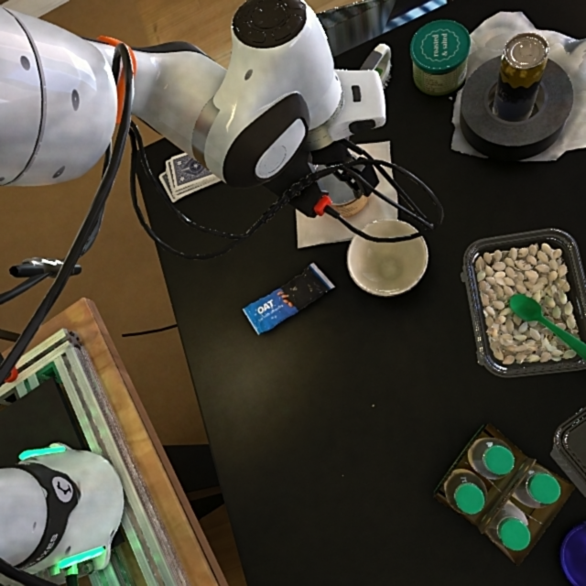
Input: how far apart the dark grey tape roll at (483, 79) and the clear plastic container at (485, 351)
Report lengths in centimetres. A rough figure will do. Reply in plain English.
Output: distance from the dark grey tape roll at (483, 79) to the clear plastic container at (485, 351) is roughly 41 cm
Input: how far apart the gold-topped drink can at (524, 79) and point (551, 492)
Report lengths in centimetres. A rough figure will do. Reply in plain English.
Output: distance from the gold-topped drink can at (524, 79) to point (551, 492) is roughly 52 cm
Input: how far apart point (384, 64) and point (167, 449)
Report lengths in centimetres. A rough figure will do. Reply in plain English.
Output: distance from point (384, 64) to point (167, 449) is roughly 74 cm
